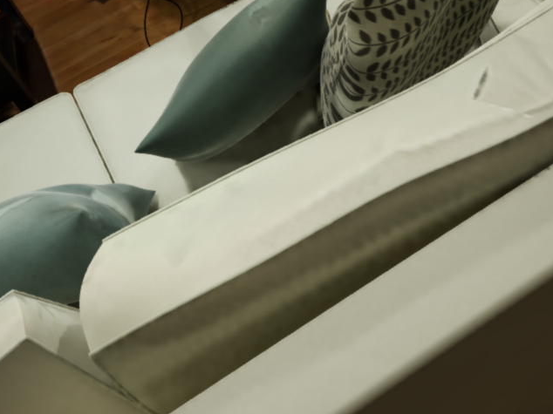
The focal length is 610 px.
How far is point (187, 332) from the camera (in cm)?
60.6
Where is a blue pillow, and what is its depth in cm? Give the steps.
Position in the image: (246, 55)
Edges: (136, 152), (326, 11)
Apparent size = sqrt((326 - 136)^2 + (152 - 11)^2) = 237 px
Physical size: about 35.6 cm
Depth = focal length * physical size / apparent size = 610 * 35.6 / 237 = 91.6 cm
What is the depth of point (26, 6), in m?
2.61
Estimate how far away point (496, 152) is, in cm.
61.3
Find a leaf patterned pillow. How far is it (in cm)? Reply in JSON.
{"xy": [377, 31], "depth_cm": 74.7}
